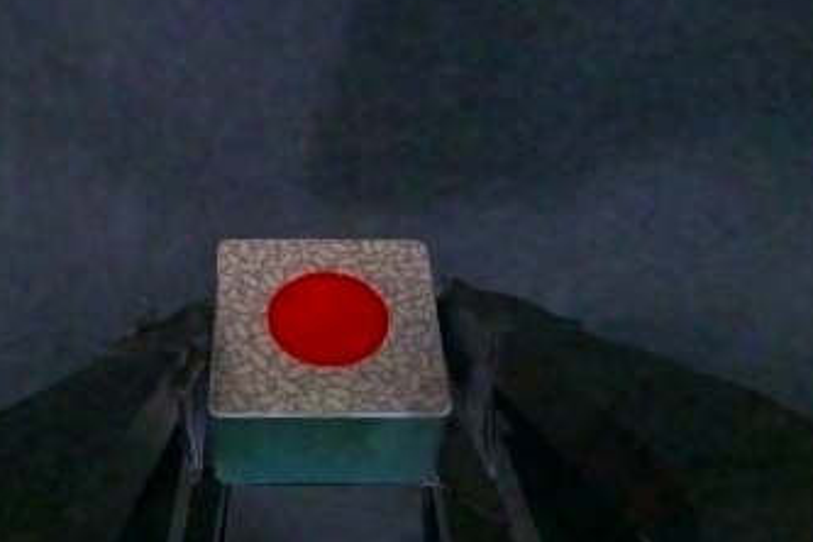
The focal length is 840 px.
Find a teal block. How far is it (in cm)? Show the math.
Pixel: (291, 379)
Endpoints: (329, 239), (329, 483)
Apparent span = 483 - 239 = 244 px
Physical span ≈ 4.1 cm
Depth = focal length × physical span / apparent span = 840 × 4.1 / 244 = 14.1 cm
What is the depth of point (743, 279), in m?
0.20
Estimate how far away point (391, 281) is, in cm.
14.2
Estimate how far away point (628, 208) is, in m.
0.18
